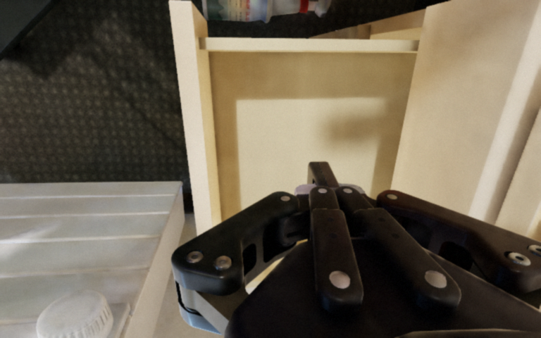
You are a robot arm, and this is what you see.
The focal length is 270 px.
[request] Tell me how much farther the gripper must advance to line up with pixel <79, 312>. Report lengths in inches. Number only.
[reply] 1.5
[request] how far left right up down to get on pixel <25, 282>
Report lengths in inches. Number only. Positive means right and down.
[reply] -14.1, +8.3
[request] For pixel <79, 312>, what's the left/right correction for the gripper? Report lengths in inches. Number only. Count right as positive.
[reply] -8.8
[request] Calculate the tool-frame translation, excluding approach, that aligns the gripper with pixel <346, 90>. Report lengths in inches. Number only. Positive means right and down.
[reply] +3.3, -0.8
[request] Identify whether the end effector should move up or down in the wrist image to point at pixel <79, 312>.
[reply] down
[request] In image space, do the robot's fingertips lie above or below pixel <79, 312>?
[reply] above
